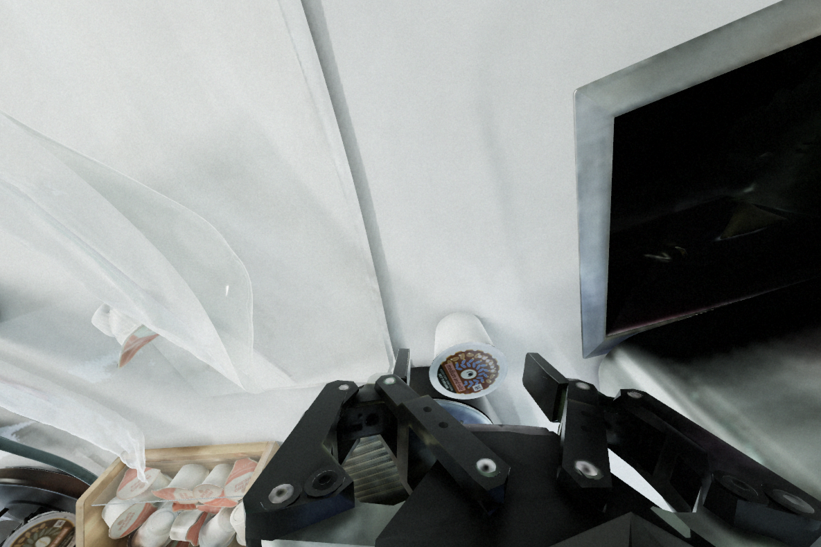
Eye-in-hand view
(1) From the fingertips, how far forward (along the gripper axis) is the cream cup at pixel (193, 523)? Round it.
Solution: 0.06m
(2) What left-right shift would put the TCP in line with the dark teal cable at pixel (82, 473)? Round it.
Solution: left: 0.39m
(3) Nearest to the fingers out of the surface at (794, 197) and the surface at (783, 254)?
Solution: the surface at (783, 254)
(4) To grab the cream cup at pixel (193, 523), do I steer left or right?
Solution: left
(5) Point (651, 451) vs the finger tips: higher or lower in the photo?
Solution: lower
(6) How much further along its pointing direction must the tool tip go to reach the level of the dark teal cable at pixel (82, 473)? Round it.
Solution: 0.09m
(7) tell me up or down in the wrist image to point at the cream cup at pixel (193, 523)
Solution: down
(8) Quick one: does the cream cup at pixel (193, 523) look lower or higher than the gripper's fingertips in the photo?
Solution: lower
